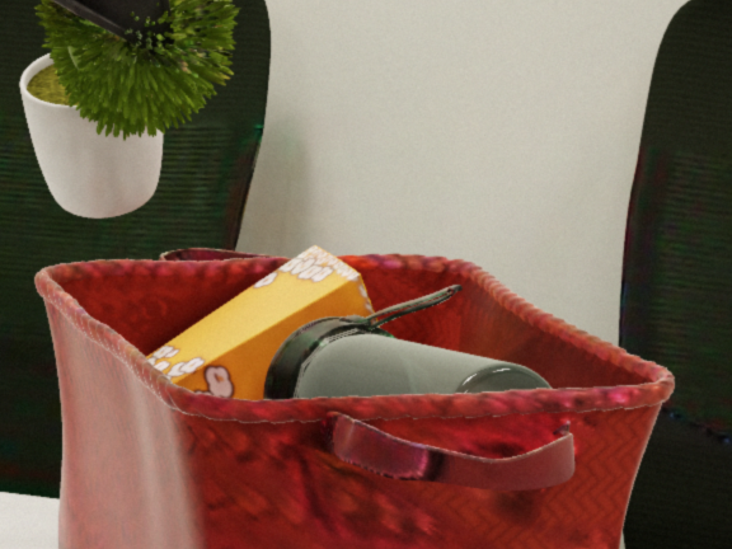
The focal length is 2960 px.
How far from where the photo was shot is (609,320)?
8.245 feet

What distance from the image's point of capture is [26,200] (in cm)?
259.0

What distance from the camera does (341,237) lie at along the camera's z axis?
2.597 metres

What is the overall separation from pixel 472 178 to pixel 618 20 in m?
0.191

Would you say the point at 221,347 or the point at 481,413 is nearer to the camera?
the point at 481,413

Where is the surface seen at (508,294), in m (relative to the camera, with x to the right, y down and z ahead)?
(0.083, 0.011, 1.715)

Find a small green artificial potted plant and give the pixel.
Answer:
[101, 126]

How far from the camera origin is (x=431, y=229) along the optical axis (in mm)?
2562

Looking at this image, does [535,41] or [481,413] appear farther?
[535,41]

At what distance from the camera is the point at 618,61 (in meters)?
2.470

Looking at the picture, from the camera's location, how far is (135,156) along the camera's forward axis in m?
1.590

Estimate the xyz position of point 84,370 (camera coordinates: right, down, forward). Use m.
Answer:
(-0.157, 0.053, 1.653)

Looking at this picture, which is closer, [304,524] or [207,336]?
[304,524]

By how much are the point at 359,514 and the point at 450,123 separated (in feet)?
3.619

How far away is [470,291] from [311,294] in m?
0.118

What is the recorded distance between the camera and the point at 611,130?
248.2 cm

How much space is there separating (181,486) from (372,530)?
0.098m

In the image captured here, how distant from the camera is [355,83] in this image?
2566 millimetres
